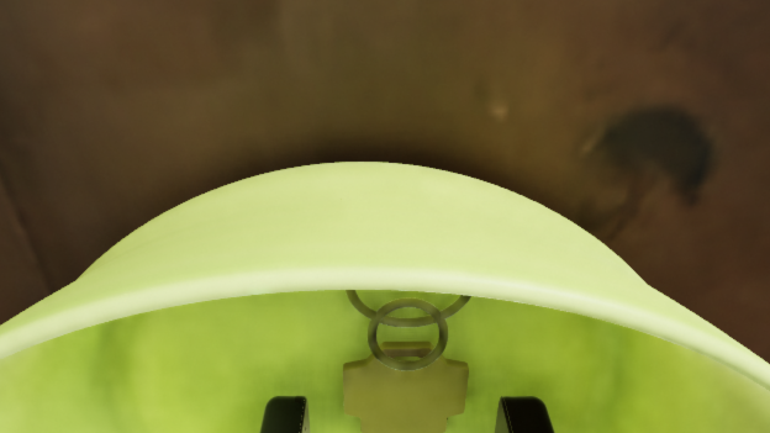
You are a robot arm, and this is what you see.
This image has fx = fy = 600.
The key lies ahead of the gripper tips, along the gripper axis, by 5 mm.
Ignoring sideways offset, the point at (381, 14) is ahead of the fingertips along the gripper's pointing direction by 13 mm.
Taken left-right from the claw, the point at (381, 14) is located 4 mm left.
